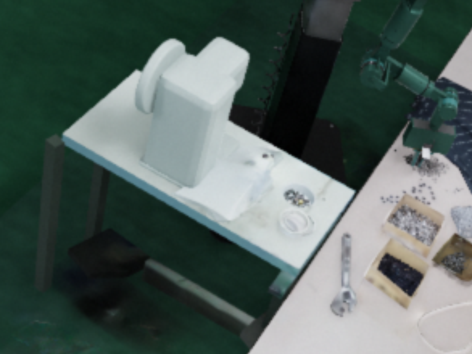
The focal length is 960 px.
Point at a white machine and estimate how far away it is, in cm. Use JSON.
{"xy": [219, 172], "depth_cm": 285.9}
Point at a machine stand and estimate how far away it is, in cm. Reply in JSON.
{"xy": [118, 126], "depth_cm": 290.0}
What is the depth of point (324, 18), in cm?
303.9
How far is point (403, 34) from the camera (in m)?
2.663
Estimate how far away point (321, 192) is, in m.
2.999
